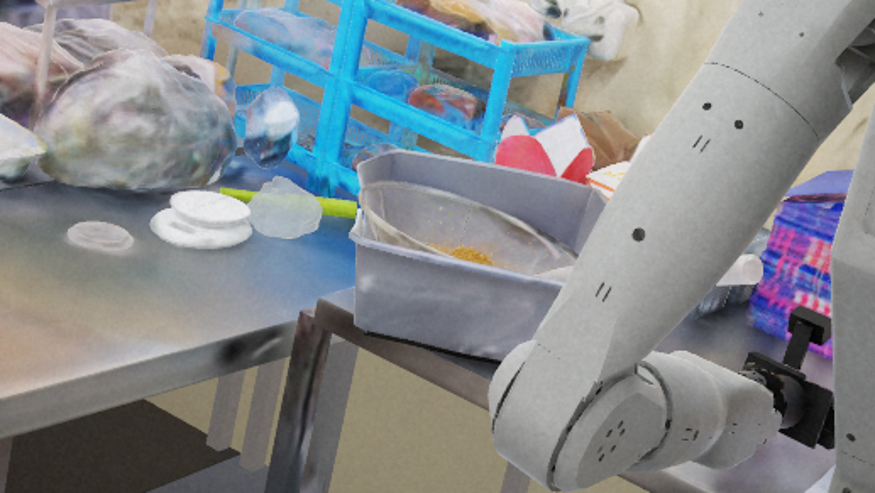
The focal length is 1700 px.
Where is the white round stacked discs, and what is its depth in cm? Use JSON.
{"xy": [210, 221], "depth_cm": 230.2}
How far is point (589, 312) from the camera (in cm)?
130.0
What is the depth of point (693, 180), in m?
1.299
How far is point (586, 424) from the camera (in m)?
1.298
